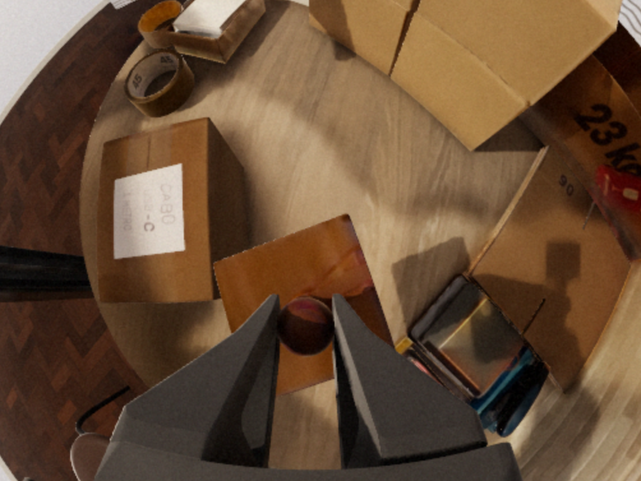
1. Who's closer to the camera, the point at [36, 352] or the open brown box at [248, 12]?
the open brown box at [248, 12]
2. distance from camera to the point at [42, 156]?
1150 mm
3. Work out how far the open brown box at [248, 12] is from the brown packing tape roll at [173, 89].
162 mm
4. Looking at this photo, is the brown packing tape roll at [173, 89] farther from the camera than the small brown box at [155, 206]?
yes
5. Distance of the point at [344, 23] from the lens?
326 mm
